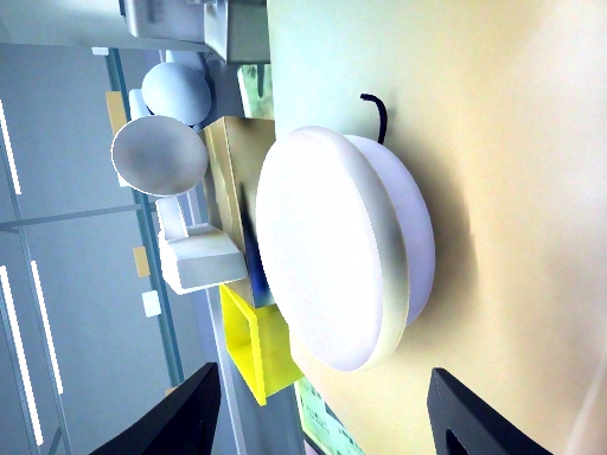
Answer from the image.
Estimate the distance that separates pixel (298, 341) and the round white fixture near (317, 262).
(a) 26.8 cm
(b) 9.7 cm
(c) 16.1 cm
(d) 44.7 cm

(c)

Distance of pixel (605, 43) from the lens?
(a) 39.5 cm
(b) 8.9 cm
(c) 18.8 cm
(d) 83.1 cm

(b)

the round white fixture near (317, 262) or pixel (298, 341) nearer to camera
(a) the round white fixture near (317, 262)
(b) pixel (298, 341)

(a)

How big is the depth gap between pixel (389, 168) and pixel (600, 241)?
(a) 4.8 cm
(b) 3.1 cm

(a)

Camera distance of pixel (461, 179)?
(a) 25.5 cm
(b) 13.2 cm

(b)

